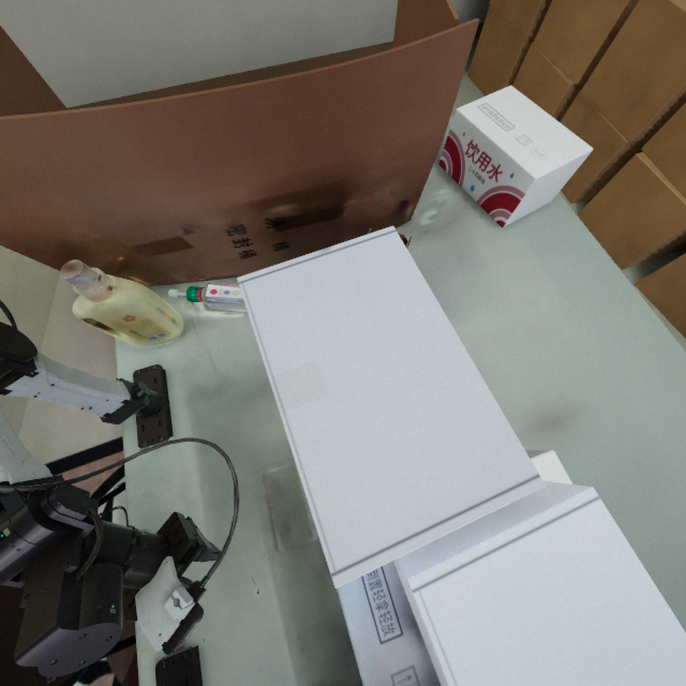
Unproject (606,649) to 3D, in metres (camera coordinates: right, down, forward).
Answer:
(0.249, 0.289, 0.279)

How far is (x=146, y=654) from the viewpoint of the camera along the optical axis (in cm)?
58.5

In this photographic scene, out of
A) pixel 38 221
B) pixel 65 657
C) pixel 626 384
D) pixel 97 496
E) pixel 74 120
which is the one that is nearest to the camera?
pixel 65 657

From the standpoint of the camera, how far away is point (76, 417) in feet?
4.070

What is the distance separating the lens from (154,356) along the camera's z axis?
2.652ft

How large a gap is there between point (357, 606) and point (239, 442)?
1.374ft

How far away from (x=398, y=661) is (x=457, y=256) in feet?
3.035

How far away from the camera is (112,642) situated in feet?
0.915

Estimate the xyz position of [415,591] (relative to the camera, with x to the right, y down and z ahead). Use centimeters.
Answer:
(7.3, 24.9, 29.6)

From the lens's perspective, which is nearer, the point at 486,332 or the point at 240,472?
the point at 240,472

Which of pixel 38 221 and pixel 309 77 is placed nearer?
pixel 309 77

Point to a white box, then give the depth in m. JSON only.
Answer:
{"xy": [340, 369], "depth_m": 0.342}

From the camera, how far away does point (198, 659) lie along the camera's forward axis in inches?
22.79

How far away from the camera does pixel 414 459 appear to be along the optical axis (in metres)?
0.307

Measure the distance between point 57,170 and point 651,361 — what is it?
136.6 cm

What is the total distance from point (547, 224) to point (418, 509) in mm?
1049

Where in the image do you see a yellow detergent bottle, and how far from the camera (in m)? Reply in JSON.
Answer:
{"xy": [145, 319], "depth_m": 0.691}

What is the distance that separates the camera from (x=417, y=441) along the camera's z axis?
31.3cm

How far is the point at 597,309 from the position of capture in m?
0.850

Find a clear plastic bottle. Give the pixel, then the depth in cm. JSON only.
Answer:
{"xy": [232, 296], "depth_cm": 79.9}
